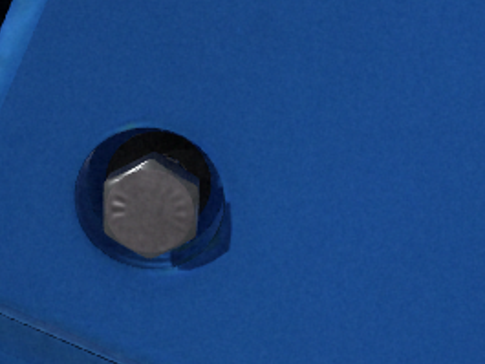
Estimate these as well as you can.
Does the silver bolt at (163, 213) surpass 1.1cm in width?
Yes.
